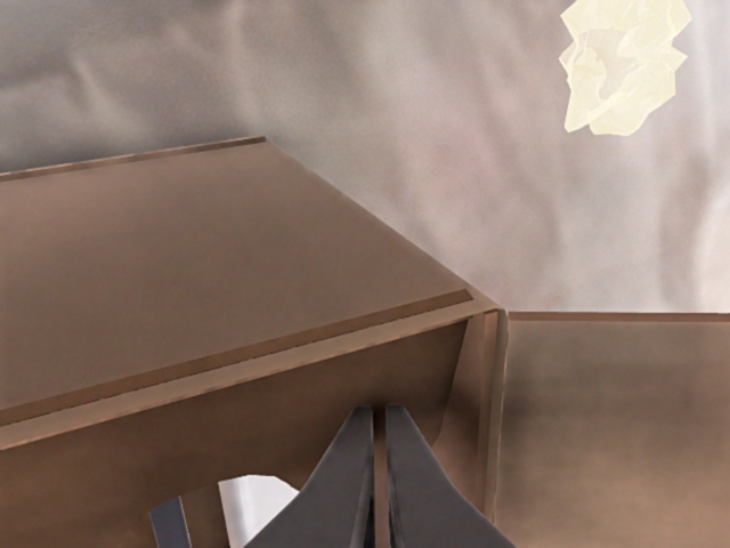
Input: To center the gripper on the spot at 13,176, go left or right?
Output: left
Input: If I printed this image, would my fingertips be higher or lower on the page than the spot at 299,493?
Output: higher
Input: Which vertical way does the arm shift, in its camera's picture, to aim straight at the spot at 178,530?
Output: down
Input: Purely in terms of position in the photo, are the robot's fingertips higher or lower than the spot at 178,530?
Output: higher
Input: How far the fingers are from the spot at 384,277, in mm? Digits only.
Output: 28
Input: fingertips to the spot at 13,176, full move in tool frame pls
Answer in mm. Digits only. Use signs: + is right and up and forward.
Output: -105, 18, 85
